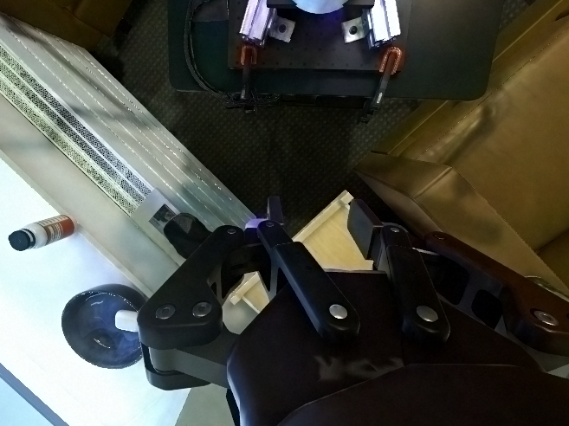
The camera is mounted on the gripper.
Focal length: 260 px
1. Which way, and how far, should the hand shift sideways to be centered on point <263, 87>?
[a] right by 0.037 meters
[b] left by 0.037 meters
[b] left by 0.037 meters
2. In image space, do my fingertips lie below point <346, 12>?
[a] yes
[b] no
[a] yes
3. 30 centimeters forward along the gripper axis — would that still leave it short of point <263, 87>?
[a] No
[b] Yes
[b] Yes
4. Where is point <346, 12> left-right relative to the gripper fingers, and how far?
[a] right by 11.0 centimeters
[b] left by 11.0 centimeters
[a] right by 11.0 centimeters
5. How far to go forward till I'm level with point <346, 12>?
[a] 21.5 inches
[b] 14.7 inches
[b] 14.7 inches
